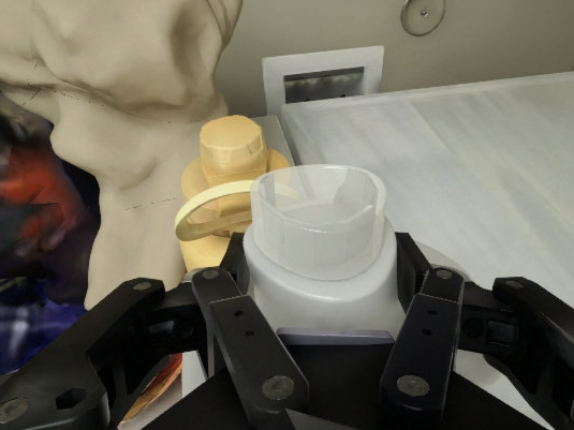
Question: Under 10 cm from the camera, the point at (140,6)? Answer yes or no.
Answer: No

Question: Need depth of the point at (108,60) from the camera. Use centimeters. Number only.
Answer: 24.0

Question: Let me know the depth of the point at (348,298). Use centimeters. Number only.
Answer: 13.6

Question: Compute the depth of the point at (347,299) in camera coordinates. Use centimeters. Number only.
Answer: 13.6

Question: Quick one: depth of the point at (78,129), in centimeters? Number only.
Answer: 29.8

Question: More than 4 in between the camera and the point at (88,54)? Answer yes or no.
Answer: Yes

